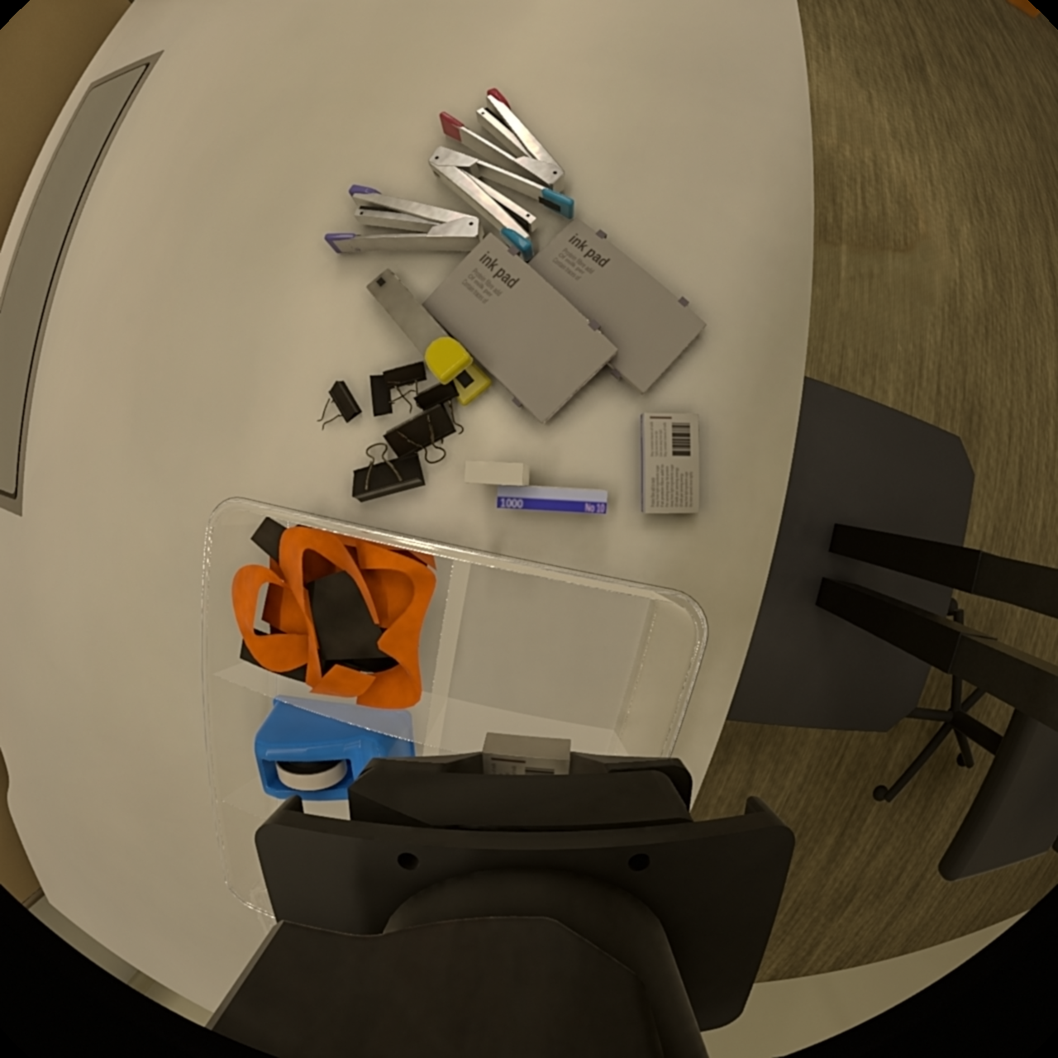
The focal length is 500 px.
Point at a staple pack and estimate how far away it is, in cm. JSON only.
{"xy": [659, 473], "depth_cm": 25.6}
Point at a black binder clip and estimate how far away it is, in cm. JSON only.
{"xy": [369, 485], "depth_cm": 26.6}
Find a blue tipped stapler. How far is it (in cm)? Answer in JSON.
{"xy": [447, 160], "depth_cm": 23.5}
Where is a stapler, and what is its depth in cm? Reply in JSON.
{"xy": [521, 142], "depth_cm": 23.3}
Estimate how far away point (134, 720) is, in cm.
30.7
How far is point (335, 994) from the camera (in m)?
0.039
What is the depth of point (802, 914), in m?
1.103
